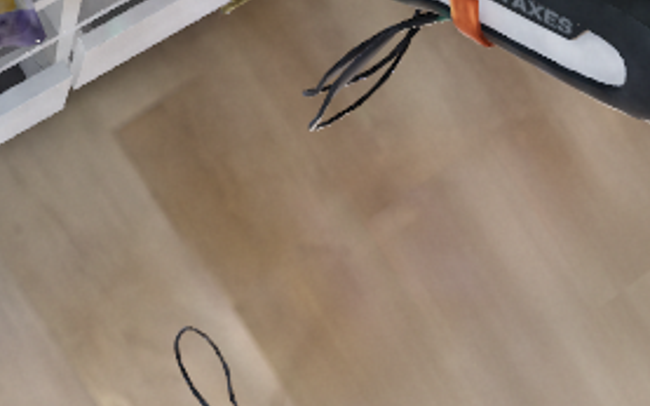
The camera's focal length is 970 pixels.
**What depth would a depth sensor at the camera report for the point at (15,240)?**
The camera is 1.30 m from the point at (15,240).

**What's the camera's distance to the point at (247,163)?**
It's about 1.40 m away.

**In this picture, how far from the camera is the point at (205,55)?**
It's 1.39 m away.

